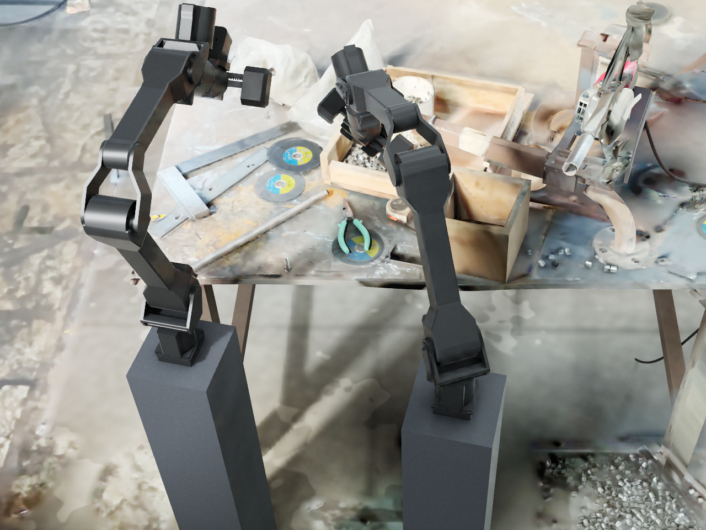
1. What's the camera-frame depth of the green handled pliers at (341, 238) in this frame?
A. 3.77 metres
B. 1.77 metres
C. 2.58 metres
B
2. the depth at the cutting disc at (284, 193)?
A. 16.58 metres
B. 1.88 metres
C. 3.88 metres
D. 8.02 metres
B
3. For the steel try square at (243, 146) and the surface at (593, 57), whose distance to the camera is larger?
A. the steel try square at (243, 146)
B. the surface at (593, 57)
A
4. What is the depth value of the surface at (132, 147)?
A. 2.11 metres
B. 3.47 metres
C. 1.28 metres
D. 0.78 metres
C
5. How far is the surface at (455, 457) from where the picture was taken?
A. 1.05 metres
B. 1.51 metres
B
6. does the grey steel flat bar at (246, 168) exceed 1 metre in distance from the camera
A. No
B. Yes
B
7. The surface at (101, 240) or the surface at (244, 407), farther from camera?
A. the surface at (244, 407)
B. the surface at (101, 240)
A
